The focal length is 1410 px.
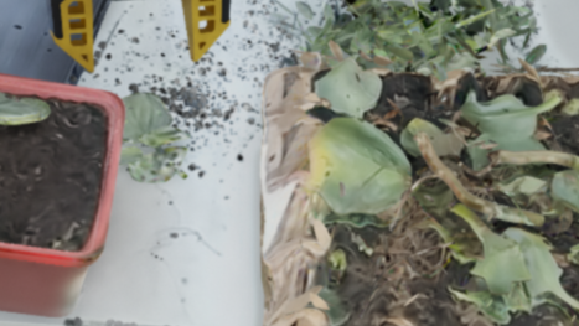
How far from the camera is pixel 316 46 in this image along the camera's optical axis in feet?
3.341

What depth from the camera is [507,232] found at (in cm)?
87.3

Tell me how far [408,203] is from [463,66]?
111mm

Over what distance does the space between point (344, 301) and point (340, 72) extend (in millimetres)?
171

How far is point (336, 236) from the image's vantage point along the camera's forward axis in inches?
34.13

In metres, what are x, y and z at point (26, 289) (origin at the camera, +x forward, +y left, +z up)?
(0.846, 0.158, -0.076)

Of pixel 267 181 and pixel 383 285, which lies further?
pixel 267 181

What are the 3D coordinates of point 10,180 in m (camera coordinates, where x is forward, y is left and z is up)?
(0.837, 0.166, -0.010)

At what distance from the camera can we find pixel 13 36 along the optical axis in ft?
3.268

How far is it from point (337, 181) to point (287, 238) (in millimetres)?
48

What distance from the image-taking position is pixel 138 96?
0.986 meters

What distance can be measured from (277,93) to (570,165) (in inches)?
7.73

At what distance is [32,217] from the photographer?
2.707 feet

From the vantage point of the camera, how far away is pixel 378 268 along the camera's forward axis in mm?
855

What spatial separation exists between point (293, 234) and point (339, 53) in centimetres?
13.8

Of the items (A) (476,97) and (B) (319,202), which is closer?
(B) (319,202)

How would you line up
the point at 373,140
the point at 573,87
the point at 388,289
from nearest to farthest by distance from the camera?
the point at 388,289 < the point at 373,140 < the point at 573,87

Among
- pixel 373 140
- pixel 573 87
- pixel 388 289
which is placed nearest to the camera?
pixel 388 289

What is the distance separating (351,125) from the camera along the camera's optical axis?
2.975ft

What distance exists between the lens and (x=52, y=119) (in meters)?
0.866

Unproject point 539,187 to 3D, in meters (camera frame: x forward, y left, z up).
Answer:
(0.901, -0.159, -0.016)

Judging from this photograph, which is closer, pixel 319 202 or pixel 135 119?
pixel 319 202

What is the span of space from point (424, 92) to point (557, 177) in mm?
108
